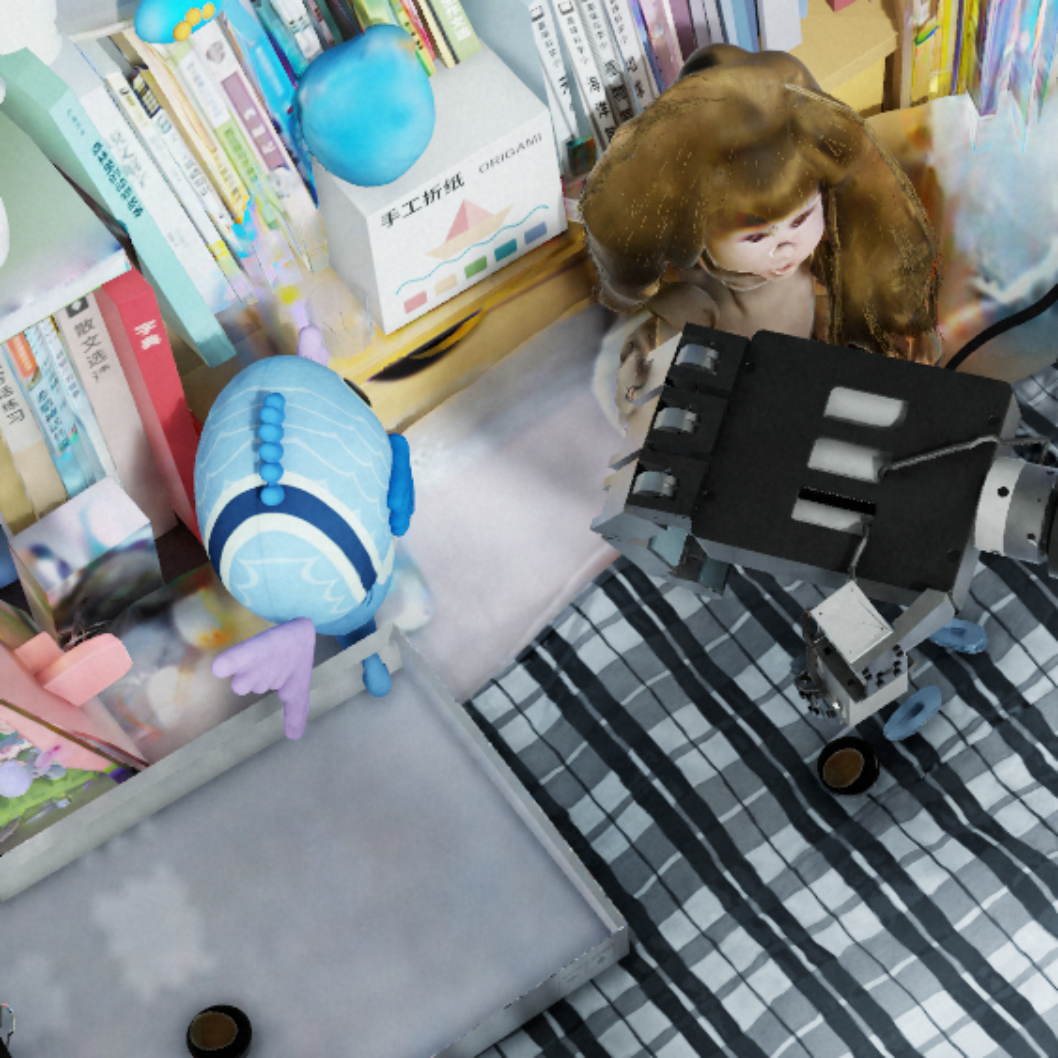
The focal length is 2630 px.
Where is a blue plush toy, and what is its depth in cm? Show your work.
Location: (294, 487)
Edge pixels: (203, 542), (409, 522)
Span in the image = sqrt((409 - 203)^2 + (542 - 522)^2) = 207 px
Real span ≈ 10.5 cm
Distance = focal length * real span / span in the image = 2630 * 10.5 / 207 = 133.4 cm
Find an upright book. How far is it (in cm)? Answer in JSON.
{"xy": [136, 316], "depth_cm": 131.3}
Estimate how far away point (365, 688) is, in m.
1.432
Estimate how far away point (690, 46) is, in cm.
149.7
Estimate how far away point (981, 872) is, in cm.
134.5
